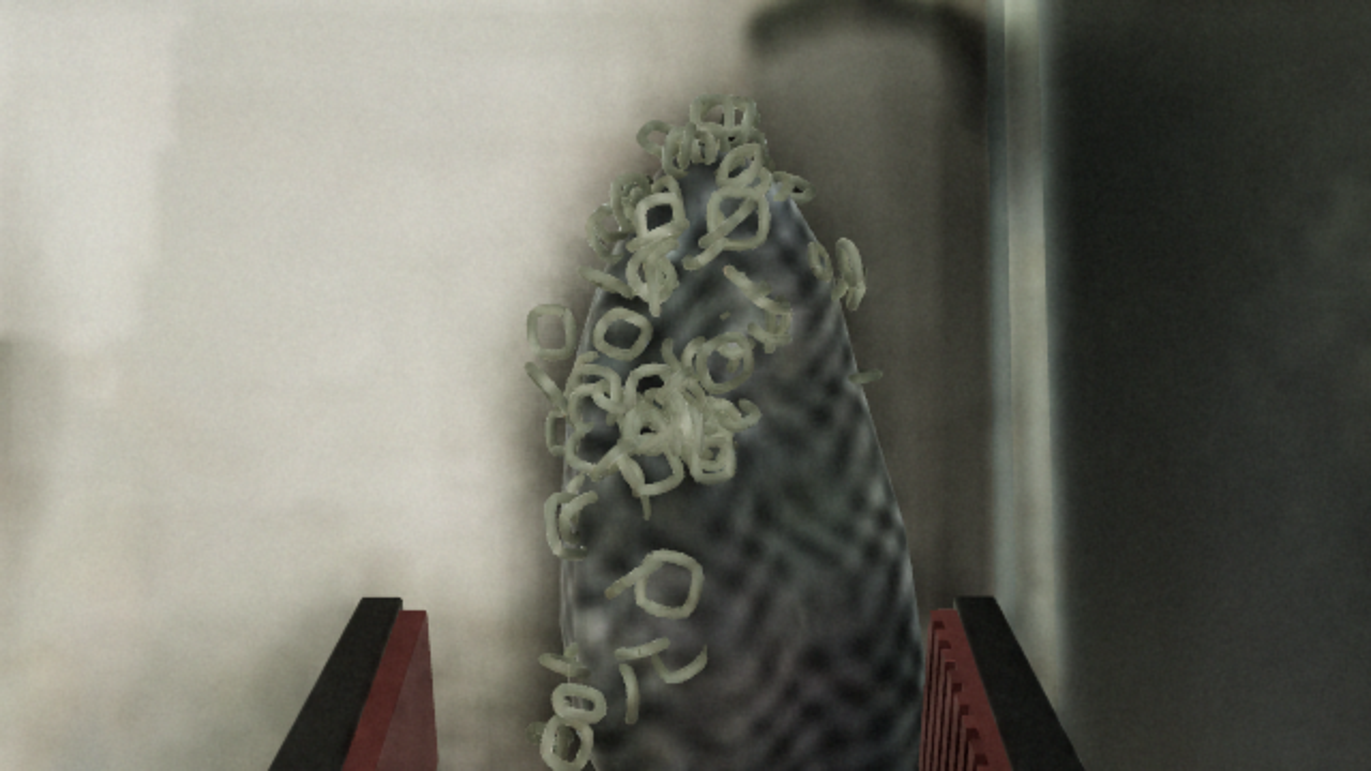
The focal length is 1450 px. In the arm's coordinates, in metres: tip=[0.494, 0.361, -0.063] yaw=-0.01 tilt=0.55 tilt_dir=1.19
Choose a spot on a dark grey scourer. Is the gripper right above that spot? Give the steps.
Dark grey scourer: at (725, 538)
Going straight down, the gripper lands at: (663, 672)
Gap right in the picture ~ 0.008 m
Gap up in the picture ~ 0.017 m
Picture right, in the arm's axes = (cos(yaw), sin(yaw)) = (cos(-0.01), sin(-0.01)) = (1.000, -0.010)
Picture up, in the arm's axes = (-sin(yaw), cos(yaw)) = (0.010, 1.000)
Move = gap right * picture right + gap up * picture up = 0.008 * (1.000, -0.010) + 0.017 * (0.010, 1.000) = (0.008, 0.017) m
Goal = tip + move = (0.494, 0.361) + (0.008, 0.017) = (0.502, 0.378) m
Length of the move = sqrt(0.008**2 + 0.017**2) = 0.019 m
Lined up (within 0.02 m)? 0.019 < 0.02, so yes
